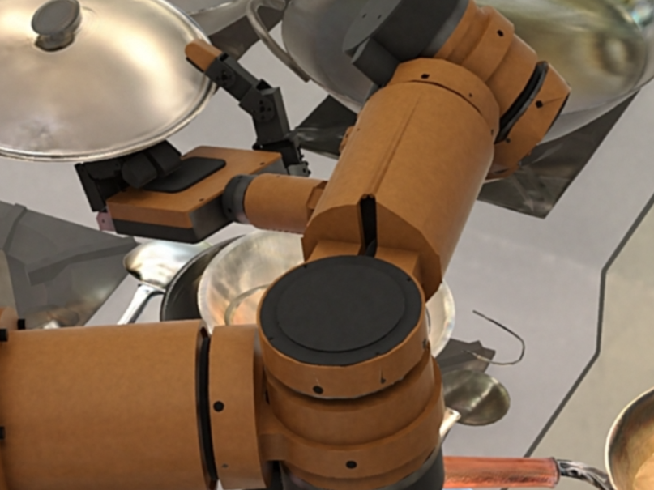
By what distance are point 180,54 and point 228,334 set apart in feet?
2.25

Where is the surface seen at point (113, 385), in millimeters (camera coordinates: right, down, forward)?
(-153, 101, 2239)

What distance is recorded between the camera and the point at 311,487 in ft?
7.46

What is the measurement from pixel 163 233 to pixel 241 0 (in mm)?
546

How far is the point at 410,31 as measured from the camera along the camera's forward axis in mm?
2386

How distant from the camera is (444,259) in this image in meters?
2.27

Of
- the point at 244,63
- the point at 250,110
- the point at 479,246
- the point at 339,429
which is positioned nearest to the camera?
the point at 339,429

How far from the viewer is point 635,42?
10.840 feet

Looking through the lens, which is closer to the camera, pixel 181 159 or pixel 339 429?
pixel 339 429

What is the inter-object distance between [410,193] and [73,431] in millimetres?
299

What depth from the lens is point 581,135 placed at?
3.30 m

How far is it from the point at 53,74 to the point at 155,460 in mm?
691

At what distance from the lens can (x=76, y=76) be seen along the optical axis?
2845 mm

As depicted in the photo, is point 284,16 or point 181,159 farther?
point 284,16

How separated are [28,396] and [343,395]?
0.23 metres

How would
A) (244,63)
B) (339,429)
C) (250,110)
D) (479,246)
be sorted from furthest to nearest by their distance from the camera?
(244,63) > (479,246) > (250,110) > (339,429)

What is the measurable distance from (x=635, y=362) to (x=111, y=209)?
0.62 m

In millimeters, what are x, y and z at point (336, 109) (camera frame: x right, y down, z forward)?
(10, -146, 3351)

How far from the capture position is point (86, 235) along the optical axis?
333.1 cm

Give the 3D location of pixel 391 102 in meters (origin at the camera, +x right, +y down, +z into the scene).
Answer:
(0.049, -0.107, 2.341)

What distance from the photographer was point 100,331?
7.478 ft

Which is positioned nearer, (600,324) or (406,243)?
(406,243)

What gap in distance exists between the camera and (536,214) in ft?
10.50
